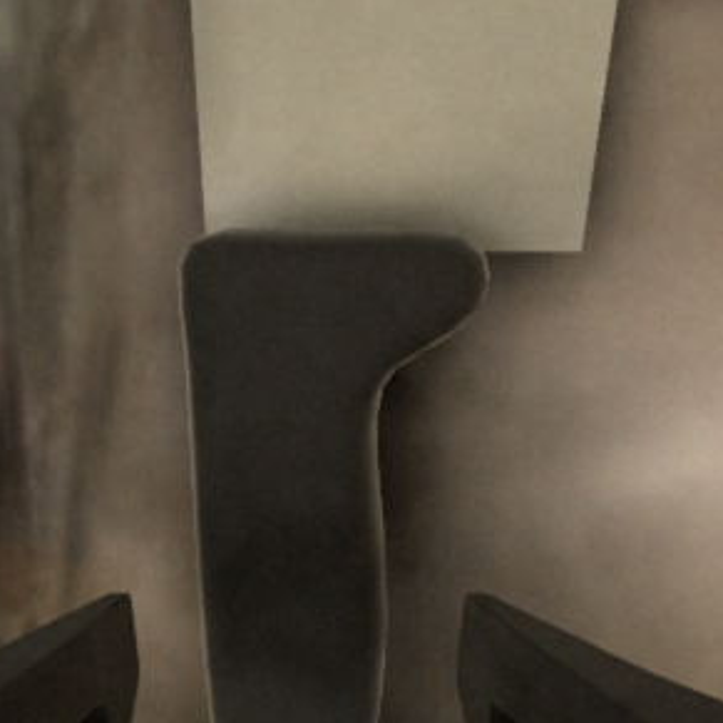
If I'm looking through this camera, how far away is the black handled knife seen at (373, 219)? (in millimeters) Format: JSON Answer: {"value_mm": 84}
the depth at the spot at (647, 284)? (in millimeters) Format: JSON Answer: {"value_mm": 94}
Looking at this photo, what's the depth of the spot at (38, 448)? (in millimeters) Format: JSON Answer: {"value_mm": 111}
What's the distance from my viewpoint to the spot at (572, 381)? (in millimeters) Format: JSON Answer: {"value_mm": 98}
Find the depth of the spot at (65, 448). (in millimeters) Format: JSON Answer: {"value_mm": 110}
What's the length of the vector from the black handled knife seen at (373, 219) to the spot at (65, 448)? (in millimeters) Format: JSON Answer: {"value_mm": 68}
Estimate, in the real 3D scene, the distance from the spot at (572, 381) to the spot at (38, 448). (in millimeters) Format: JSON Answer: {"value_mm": 89}
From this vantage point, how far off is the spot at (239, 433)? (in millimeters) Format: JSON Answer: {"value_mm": 81}
